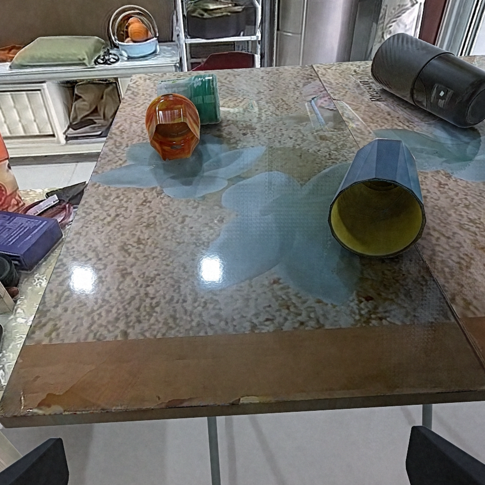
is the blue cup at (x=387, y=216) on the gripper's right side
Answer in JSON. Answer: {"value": true}
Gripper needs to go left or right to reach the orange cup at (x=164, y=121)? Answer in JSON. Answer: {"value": "left"}
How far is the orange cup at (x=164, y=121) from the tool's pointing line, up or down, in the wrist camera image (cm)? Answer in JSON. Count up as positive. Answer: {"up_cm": 6.4}
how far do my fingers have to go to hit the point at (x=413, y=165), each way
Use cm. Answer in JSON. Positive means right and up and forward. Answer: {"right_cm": 16.6, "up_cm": 2.9, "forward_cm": 30.9}
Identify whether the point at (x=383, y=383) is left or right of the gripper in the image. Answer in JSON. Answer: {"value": "right"}
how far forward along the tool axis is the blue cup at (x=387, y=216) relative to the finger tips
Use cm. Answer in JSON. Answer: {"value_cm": 31.2}
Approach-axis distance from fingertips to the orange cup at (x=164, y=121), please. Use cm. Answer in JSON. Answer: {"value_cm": 41.7}
